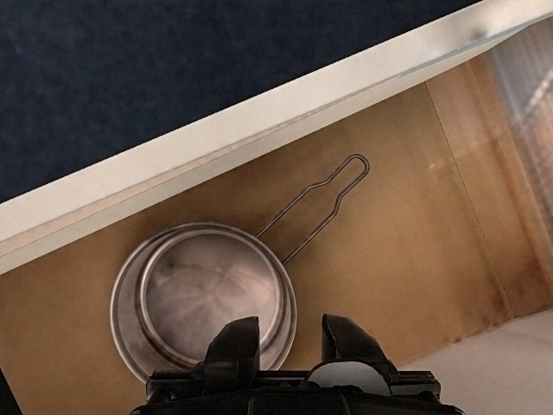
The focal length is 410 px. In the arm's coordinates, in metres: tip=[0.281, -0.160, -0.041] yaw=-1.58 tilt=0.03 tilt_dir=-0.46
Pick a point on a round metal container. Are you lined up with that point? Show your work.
Round metal container: at (176, 271)
Where the gripper would land: (285, 303)
Offset right in the image ≈ -0.063 m
Offset up in the image ≈ 0.018 m
Image right, in the arm's axes = (cos(yaw), sin(yaw)) = (cos(-1.58), sin(-1.58)) = (-0.009, -1.000)
Image up, in the arm's axes = (-sin(yaw), cos(yaw)) = (1.000, -0.009)
Move = offset right × image right + offset up × image up = -0.063 × (-0.009, -1.000) + 0.018 × (1.000, -0.009) = (0.019, 0.063) m
New position = tip + move = (0.281, -0.160) + (0.019, 0.063) = (0.300, -0.097) m
Distance to move = √(0.019² + 0.063²) = 0.066 m
Lined up (within 0.02 m)? 0.066 ≥ 0.02, so no
